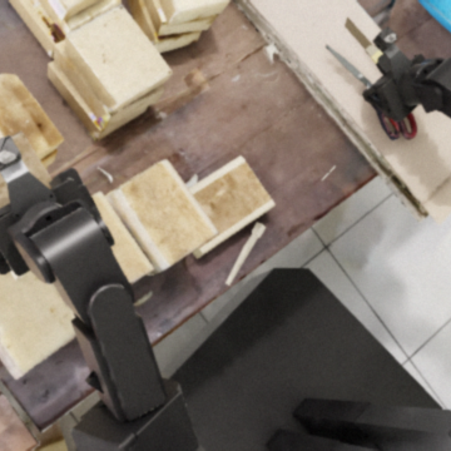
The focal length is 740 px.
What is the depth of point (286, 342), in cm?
174.6
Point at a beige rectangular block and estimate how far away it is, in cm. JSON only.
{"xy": [72, 74], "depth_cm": 111.6}
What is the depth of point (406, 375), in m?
1.823
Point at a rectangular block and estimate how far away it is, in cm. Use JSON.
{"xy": [153, 207], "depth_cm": 99.2}
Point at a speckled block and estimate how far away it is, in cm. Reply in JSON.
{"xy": [119, 44], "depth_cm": 107.4}
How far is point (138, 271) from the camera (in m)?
0.969
